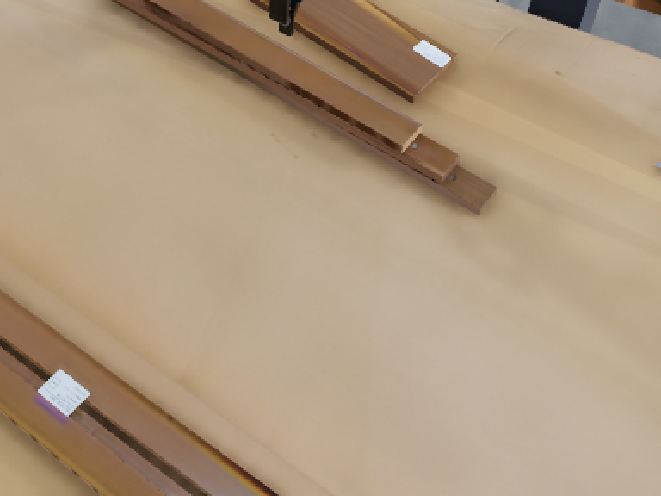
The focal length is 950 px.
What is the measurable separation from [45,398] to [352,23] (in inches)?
29.28

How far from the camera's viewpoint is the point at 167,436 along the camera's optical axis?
1329 mm

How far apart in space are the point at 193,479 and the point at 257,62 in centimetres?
61.5

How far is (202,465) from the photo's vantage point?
51.48 inches

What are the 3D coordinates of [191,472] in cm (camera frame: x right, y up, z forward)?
(-18.8, -30.5, 130.2)

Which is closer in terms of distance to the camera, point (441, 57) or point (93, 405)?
point (93, 405)

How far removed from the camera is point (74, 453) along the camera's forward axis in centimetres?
129.3

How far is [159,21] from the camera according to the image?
1520 mm

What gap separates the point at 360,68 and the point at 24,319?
63.7cm

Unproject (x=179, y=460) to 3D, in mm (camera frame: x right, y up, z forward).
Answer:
(-206, -291, 1311)

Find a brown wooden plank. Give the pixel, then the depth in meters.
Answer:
(482, 192), 1.364 meters

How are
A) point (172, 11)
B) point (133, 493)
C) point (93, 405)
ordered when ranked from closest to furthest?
point (133, 493) < point (93, 405) < point (172, 11)

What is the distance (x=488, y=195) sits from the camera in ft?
4.466

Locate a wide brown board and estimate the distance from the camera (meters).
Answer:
(345, 33), 1.526 meters

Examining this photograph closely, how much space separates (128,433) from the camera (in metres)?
1.335

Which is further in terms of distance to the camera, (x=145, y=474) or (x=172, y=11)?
(x=172, y=11)

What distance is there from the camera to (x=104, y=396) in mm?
1359

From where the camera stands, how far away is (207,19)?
1486mm

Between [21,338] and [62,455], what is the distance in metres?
0.206
